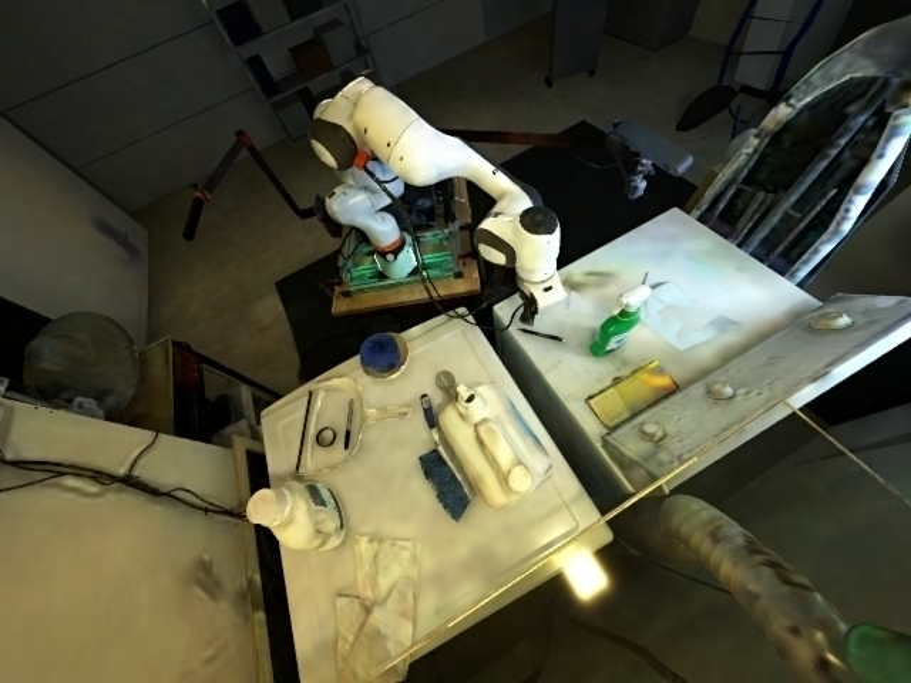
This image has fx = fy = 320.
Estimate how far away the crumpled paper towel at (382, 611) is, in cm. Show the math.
Physical size ≈ 15.5 cm
Edges: (336, 607), (412, 614)
Size in pixels = √((412 − 336)² + (614 − 607)²) = 76 px
Distance from the camera = focal length × physical size / size in pixels = 320 × 15.5 / 76 = 65.3 cm
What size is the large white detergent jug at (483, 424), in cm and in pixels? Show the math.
Physical size ≈ 21.1 cm
Edges: (459, 384), (526, 496)
Size in pixels = √((526 − 459)² + (496 − 384)²) = 131 px
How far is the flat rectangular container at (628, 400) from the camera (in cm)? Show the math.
Physical size ≈ 21.7 cm
Edges: (598, 415), (667, 373)
Size in pixels = √((667 − 598)² + (415 − 373)²) = 81 px
Distance from the camera = focal length × physical size / size in pixels = 320 × 21.7 / 81 = 85.7 cm
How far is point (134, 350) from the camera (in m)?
1.03
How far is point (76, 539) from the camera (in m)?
0.52
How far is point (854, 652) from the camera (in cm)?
33.0
